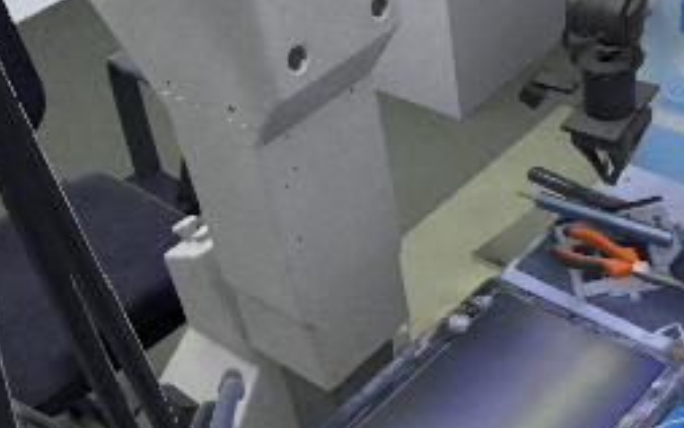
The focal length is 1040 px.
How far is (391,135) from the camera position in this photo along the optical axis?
9.432 ft

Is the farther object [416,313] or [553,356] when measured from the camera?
[416,313]

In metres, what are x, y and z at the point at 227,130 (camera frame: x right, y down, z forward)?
(-0.121, -0.089, 1.126)

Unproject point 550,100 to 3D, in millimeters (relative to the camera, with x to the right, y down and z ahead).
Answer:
(581, -315, 2881)

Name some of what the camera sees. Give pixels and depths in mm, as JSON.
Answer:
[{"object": "pen shaped screwdriver", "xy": [663, 238], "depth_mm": 1167}]

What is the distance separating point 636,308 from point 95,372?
2.632 feet

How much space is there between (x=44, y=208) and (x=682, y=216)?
3.304ft

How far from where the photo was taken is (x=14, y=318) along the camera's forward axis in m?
1.671

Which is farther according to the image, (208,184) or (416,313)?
(416,313)

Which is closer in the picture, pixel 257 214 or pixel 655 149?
pixel 257 214

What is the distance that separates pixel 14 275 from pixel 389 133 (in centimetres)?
135.0

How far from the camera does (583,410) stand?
1.024 metres

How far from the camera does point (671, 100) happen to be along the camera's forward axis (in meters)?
1.912

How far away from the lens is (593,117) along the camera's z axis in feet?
3.579

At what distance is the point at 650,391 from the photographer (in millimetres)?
1030

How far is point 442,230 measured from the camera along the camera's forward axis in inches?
98.99

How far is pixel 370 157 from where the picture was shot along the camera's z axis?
124.3 centimetres

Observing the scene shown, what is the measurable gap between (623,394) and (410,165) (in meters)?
1.750
